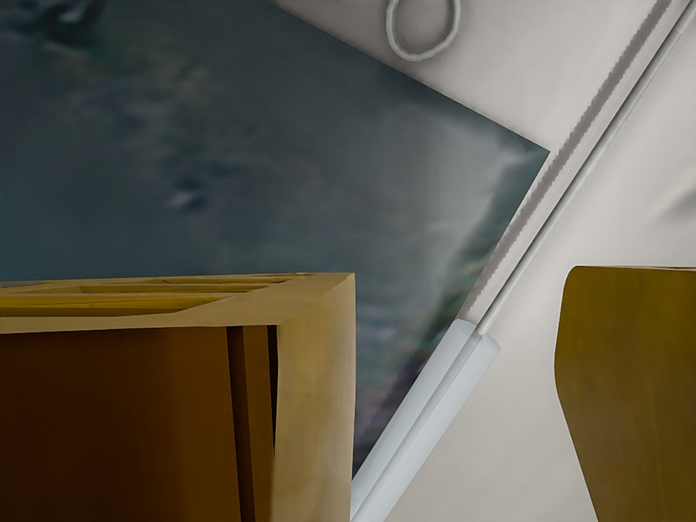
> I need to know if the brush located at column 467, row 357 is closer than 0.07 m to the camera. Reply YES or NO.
NO.
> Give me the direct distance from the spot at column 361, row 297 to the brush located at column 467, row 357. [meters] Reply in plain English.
Going straight from the spot at column 361, row 297 to the brush located at column 467, row 357 covers 0.022 m.
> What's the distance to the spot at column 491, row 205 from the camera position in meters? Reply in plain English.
In camera coordinates, the spot at column 491, row 205 has a depth of 0.127 m.
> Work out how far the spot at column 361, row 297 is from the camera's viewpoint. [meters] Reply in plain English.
The camera sees the spot at column 361, row 297 at a depth of 0.132 m.
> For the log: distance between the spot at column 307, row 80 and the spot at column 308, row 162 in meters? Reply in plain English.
The distance from the spot at column 307, row 80 to the spot at column 308, row 162 is 0.014 m.
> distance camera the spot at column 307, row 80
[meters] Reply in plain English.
The depth of the spot at column 307, row 80 is 0.117 m.
